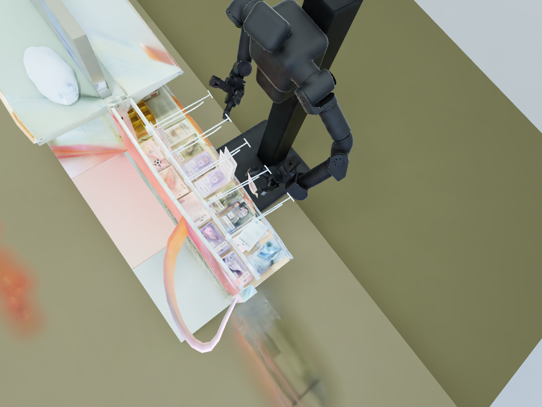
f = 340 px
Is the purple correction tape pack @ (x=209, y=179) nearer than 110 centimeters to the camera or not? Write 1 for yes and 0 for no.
0
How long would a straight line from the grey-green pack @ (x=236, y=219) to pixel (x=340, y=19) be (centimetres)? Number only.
93
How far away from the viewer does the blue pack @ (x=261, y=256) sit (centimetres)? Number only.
157
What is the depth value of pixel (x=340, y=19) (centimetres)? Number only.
128
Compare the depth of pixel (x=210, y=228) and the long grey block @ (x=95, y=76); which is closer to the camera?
long grey block @ (x=95, y=76)
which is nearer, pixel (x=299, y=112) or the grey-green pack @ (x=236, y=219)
grey-green pack @ (x=236, y=219)
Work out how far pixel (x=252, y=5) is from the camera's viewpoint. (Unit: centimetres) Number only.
127
